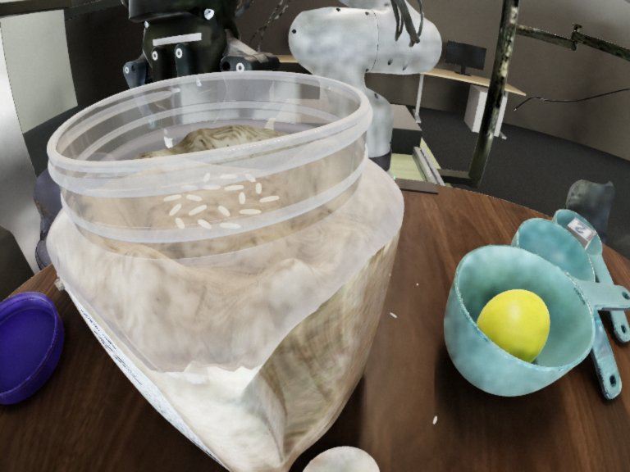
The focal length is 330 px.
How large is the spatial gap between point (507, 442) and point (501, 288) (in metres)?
0.103

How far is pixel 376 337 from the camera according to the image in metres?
0.197

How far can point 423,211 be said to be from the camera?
31.4cm

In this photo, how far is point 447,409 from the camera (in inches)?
6.11

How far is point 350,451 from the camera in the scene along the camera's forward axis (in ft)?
0.427

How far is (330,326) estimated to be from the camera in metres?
0.082

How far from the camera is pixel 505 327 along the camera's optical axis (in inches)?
5.73

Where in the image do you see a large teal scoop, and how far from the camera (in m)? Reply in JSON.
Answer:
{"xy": [578, 324], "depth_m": 0.145}

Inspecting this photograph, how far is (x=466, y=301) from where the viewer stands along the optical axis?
0.198 meters

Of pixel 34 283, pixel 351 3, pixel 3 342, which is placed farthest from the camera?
pixel 351 3

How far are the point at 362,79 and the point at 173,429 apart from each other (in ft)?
1.622

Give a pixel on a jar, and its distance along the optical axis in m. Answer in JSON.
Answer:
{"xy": [211, 279], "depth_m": 0.056}

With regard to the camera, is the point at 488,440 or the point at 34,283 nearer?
the point at 488,440

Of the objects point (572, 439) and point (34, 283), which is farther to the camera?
point (34, 283)

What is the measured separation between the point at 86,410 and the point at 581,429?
300 millimetres

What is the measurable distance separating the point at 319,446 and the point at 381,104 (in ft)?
1.604

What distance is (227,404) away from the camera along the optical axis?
0.180ft

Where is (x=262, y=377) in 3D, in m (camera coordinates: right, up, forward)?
(-0.013, -0.034, 0.073)

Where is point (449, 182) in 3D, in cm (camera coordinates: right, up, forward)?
(38.5, 15.4, 87.6)
